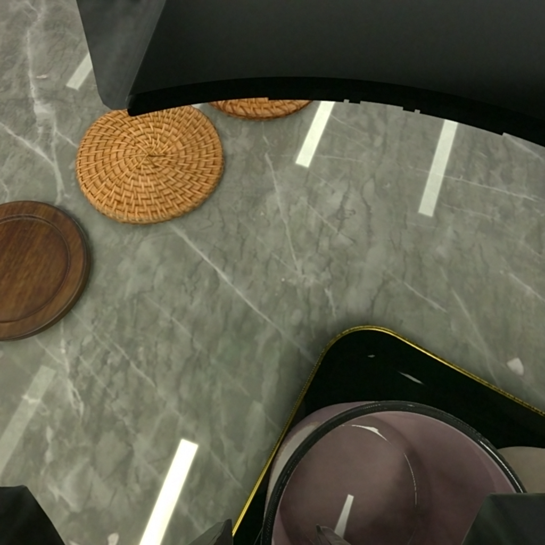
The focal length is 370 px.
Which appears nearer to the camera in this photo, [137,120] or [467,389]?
[467,389]

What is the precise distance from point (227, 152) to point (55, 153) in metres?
0.122

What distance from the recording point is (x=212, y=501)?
0.198 metres

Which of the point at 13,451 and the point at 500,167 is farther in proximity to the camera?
the point at 500,167

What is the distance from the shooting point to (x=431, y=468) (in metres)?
0.178

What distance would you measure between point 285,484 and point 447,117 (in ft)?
0.422

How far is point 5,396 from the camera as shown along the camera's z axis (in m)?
0.213

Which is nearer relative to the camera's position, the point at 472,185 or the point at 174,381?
the point at 174,381

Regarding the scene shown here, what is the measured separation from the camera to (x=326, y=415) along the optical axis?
146mm

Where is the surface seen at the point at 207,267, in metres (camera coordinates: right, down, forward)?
(-0.042, -0.003, 0.238)

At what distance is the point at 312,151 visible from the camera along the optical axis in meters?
0.265

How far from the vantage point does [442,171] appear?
0.860 feet

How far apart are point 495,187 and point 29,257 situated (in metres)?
0.314

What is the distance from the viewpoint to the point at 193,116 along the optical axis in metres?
0.265

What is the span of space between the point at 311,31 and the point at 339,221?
0.236 m

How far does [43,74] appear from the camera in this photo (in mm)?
283

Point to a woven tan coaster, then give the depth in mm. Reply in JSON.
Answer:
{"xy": [163, 158], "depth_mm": 254}

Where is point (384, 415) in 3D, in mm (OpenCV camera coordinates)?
(50, 65, 167)
